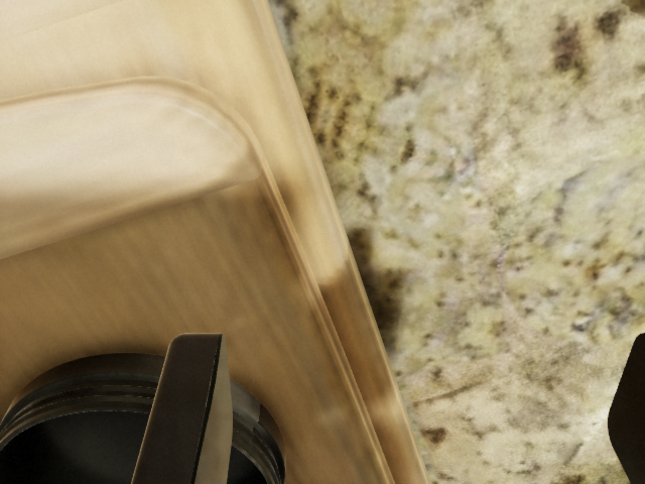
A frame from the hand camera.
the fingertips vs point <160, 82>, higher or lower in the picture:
Lower.
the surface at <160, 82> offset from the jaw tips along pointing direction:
8.4 centimetres.
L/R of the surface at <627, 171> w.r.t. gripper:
Right.
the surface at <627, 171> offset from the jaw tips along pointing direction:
11.0 centimetres.
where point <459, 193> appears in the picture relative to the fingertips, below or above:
Above.
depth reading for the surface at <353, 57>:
18.0 centimetres.
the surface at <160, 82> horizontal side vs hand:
Left.
